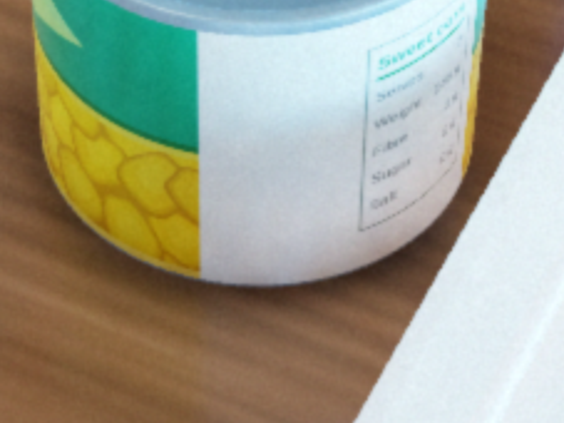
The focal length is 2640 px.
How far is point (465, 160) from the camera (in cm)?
38.4
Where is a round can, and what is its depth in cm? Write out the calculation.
Pixel: (388, 140)
Opposite edges: (39, 105), (476, 105)
Apparent size = 476 − 39 = 437 px
Actual size ≈ 6.2 cm
Distance = focal length × actual size / apparent size = 2640 × 6.2 / 437 = 37.5 cm
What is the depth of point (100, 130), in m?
0.37
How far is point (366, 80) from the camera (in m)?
0.35
